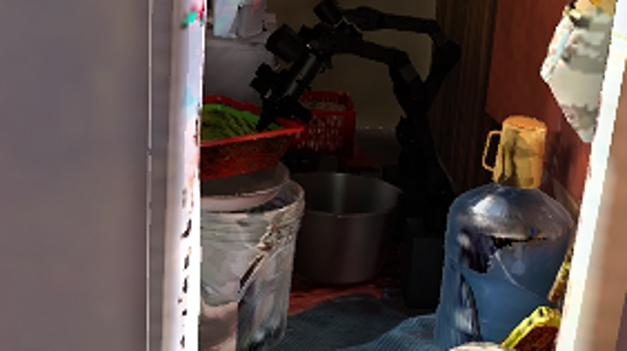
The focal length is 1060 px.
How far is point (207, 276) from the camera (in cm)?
224.1
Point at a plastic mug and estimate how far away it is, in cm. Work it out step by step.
Pixel: (519, 138)
Edge pixels: (510, 186), (517, 115)
Span in pixels = √((517 − 510)² + (186 − 115)²) = 71 px
True span ≈ 14.8 cm
Depth = focal length × true span ÷ span in pixels = 1060 × 14.8 ÷ 71 = 221.0 cm
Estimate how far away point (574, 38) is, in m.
1.61
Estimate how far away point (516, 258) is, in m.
2.16
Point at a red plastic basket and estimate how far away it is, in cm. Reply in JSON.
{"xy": [261, 156], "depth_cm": 224.4}
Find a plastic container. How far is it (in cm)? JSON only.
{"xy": [230, 23], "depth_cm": 240.9}
